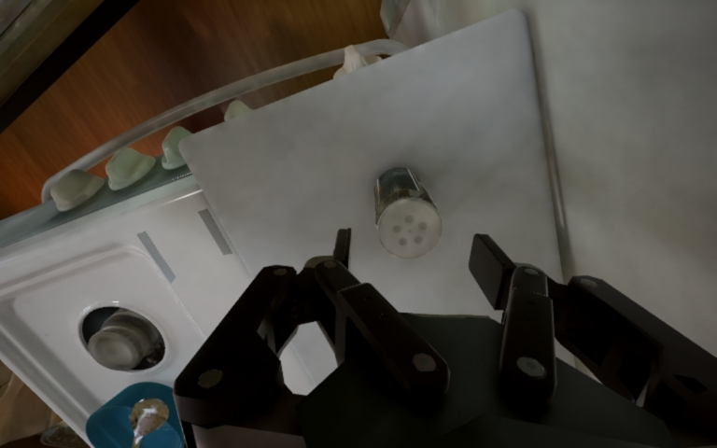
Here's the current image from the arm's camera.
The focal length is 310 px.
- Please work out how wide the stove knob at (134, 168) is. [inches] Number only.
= 1.9
